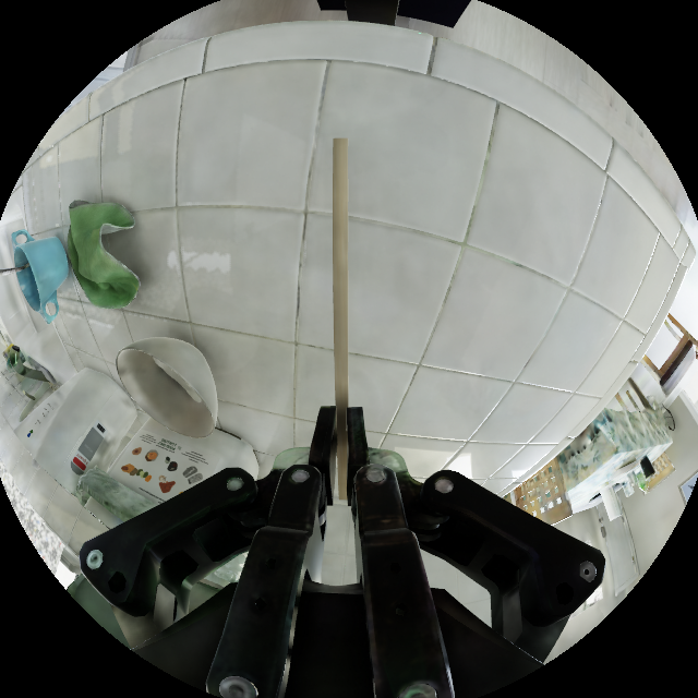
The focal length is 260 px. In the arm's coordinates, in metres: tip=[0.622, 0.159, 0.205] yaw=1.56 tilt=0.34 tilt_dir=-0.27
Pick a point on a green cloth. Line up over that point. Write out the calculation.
Green cloth: at (94, 273)
Going straight down, the gripper lands at: (357, 308)
Gap right in the picture ≈ -0.240 m
Gap up in the picture ≈ 0.061 m
Picture right, in the arm's axes = (cos(yaw), sin(yaw)) = (cos(1.56), sin(1.56)) = (0.011, 1.000)
Picture up, in the arm's axes = (-sin(yaw), cos(yaw)) = (-1.000, 0.011)
Move = gap right * picture right + gap up * picture up = -0.240 * (0.011, 1.000) + 0.061 * (-1.000, 0.011) = (-0.064, -0.239) m
Target = tip + move = (0.622, 0.159) + (-0.064, -0.239) = (0.558, -0.080) m
Length of the move = sqrt((-0.064)^2 + (-0.239)^2) = 0.247 m
Lined up to begin with (within 0.02 m)? 0.247 >= 0.02, so no
